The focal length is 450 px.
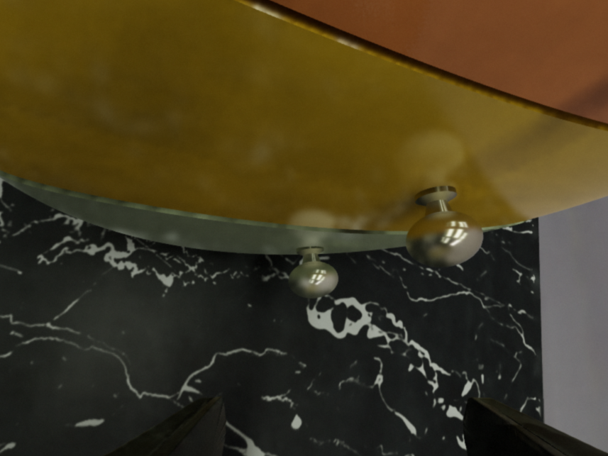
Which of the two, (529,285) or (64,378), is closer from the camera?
(64,378)

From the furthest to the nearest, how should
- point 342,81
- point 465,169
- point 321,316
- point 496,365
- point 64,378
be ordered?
point 496,365, point 321,316, point 64,378, point 465,169, point 342,81

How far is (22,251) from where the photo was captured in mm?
197

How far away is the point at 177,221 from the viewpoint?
145 mm

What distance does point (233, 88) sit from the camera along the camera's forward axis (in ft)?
0.260

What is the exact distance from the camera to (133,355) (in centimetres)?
20.4

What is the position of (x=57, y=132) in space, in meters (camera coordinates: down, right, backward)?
(-0.019, -0.050, -0.094)

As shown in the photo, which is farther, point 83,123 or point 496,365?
point 496,365

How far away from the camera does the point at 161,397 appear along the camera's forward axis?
0.669 ft

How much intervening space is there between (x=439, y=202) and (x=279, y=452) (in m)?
0.159

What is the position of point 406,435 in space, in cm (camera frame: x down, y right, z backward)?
(12.1, 5.9, -25.6)

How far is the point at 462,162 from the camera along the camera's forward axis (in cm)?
11.1

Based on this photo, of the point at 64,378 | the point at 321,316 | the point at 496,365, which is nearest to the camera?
the point at 64,378

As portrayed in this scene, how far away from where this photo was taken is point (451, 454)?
267 mm

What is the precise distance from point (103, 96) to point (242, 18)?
32 millimetres

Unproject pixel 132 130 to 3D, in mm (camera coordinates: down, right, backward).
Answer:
(-19, -34, -92)

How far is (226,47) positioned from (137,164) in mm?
46

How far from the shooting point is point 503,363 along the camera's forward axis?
12.19 inches

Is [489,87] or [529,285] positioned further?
[529,285]

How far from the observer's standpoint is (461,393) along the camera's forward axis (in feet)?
0.933

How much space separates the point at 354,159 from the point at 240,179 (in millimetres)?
29

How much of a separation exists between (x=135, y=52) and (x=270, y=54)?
21 mm

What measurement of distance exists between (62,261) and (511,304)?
29.6 centimetres
